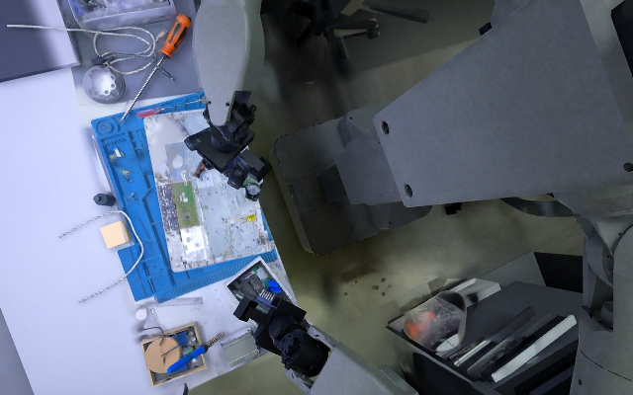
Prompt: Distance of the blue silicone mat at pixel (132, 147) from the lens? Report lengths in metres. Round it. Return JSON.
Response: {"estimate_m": 0.85}

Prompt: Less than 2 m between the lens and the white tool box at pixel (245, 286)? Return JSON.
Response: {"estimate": true}

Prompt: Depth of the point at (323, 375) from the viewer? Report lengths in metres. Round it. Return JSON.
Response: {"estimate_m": 0.59}

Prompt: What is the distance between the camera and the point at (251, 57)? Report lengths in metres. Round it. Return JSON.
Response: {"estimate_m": 0.56}

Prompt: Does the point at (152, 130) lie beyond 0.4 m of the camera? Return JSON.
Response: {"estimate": true}

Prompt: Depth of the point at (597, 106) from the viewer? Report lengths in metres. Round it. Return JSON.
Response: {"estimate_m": 0.31}

